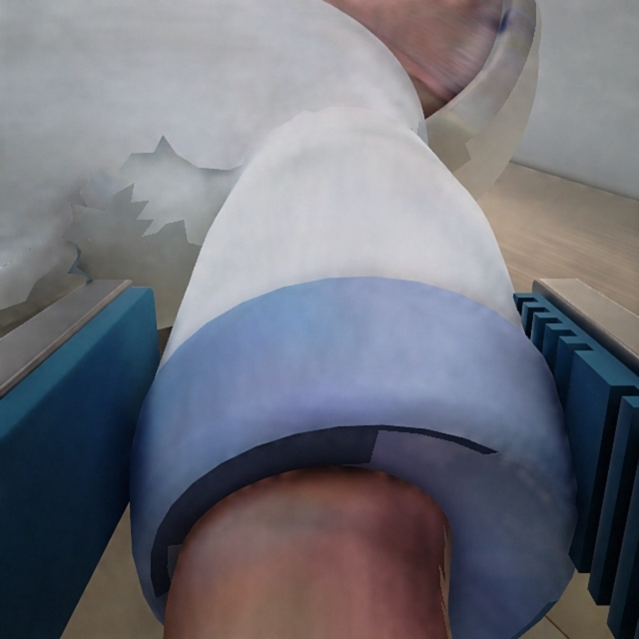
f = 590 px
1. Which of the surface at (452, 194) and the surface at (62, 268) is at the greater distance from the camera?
the surface at (62, 268)
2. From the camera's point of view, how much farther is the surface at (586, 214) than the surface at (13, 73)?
31 cm
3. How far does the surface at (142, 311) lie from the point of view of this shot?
7 cm
